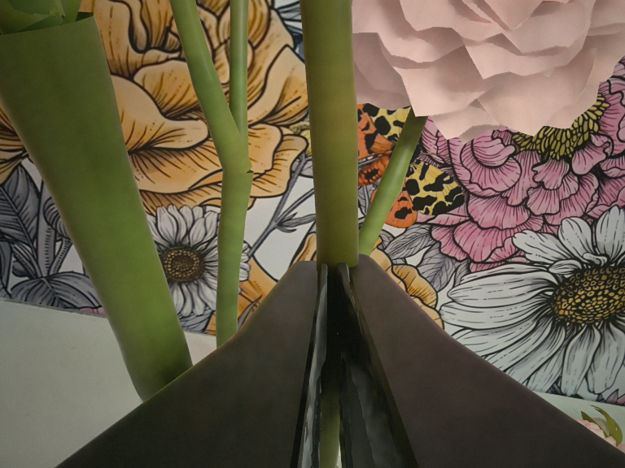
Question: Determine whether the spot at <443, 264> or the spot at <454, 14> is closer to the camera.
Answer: the spot at <454, 14>

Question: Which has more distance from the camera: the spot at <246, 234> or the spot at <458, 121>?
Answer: the spot at <246, 234>

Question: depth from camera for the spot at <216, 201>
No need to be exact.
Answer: roughly 18 in

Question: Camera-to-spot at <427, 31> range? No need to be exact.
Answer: roughly 4 in

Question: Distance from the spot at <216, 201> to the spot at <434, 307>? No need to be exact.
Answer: roughly 10 in

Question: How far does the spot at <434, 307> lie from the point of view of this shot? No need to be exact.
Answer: roughly 21 in

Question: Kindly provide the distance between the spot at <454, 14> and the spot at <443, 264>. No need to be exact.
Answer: roughly 17 in

